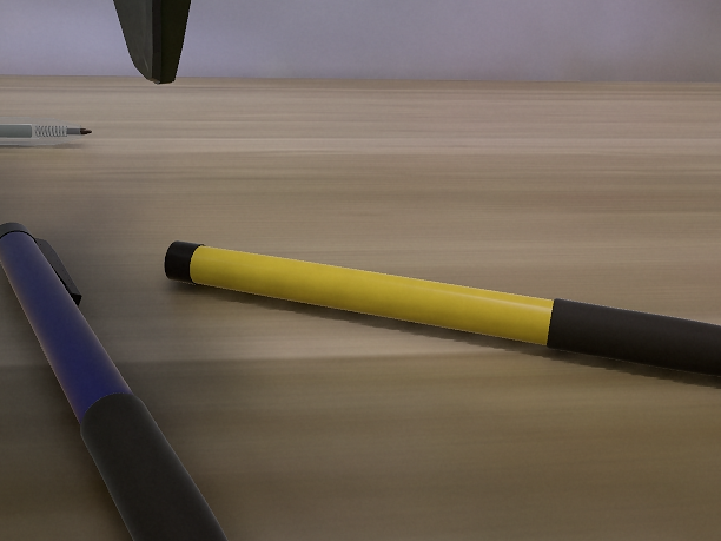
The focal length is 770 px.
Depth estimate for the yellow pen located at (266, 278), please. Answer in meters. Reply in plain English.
Somewhere near 0.176 m.
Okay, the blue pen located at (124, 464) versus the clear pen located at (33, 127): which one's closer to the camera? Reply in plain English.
The blue pen is in front.
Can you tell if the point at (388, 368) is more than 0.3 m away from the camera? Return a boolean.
False
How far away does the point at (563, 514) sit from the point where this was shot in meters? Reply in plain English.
Approximately 0.118 m.
